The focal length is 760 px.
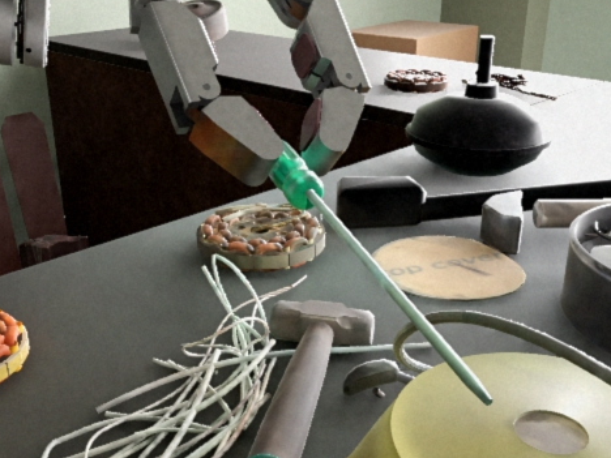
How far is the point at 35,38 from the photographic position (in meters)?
0.786

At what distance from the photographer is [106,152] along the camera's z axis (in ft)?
7.150

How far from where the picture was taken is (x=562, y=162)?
1087mm

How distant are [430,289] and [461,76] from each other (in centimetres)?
108.9

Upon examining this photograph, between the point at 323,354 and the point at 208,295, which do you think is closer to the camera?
the point at 323,354

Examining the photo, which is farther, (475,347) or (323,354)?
(475,347)

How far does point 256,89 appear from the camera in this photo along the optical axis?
1637mm

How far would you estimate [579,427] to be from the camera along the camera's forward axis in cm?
35.6

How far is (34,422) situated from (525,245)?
524 mm

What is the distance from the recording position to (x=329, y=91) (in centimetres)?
49.4

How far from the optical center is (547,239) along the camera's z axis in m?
0.823

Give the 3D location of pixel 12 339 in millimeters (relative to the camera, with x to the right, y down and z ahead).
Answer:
(-222, 84, 565)

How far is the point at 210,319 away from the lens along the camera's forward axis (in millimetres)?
652

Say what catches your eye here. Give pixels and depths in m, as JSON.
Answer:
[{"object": "black rounded vessel", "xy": [464, 145], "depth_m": 0.971}, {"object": "large green screwdriver", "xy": [291, 171], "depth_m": 0.465}, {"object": "round beige disc", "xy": [443, 273], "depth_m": 0.733}]

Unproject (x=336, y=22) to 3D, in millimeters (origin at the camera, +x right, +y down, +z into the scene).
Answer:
(21, -140, 521)

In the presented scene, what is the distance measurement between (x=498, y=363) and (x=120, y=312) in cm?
36.8

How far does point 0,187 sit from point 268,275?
1.743m

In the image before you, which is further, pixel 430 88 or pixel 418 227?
pixel 430 88
